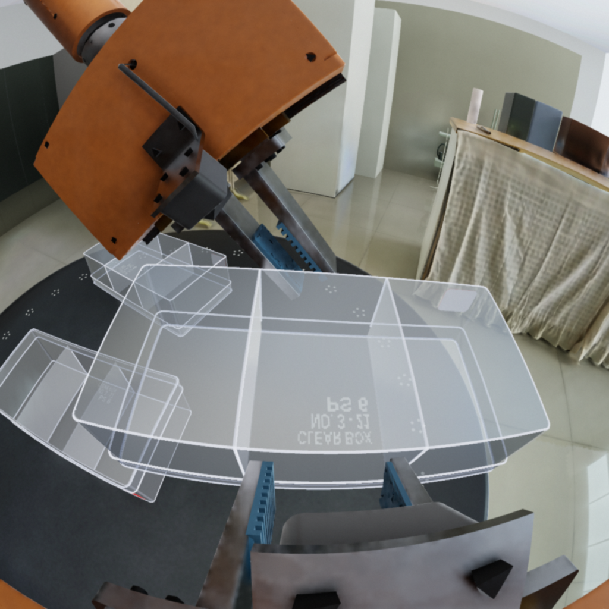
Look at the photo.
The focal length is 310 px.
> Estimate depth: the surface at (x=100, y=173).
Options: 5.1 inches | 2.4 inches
5.1 inches
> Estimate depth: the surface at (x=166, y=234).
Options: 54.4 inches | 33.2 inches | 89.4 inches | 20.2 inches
20.2 inches
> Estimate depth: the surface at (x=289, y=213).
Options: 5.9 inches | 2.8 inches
5.9 inches
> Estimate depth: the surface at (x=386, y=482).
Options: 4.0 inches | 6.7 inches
4.0 inches
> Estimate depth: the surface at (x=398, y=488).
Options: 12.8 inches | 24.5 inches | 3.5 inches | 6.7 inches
3.5 inches
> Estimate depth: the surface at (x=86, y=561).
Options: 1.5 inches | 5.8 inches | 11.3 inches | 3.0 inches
5.8 inches
